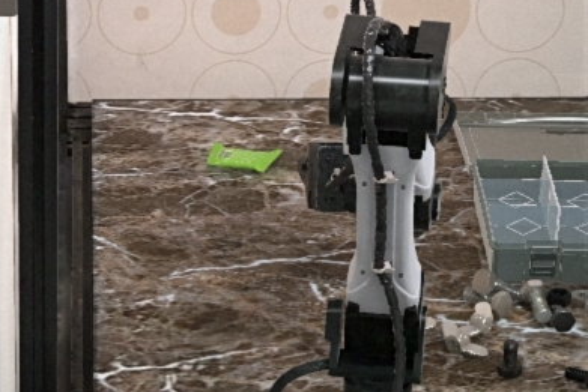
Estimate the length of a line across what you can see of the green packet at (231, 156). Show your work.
True span ≈ 7.0 cm
Edge pixels: (210, 154), (271, 161)
Apparent span = √((271 - 210)² + (161 - 154)²) = 61 px
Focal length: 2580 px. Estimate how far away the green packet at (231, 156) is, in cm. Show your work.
Depth = focal length × true span / apparent span = 2580 × 7.0 / 61 = 296.1 cm
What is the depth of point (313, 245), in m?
2.708
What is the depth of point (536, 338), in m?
2.533
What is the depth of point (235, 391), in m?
2.443
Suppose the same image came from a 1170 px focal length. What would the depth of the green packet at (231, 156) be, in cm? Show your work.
Depth = focal length × true span / apparent span = 1170 × 7.0 / 61 = 134.3 cm
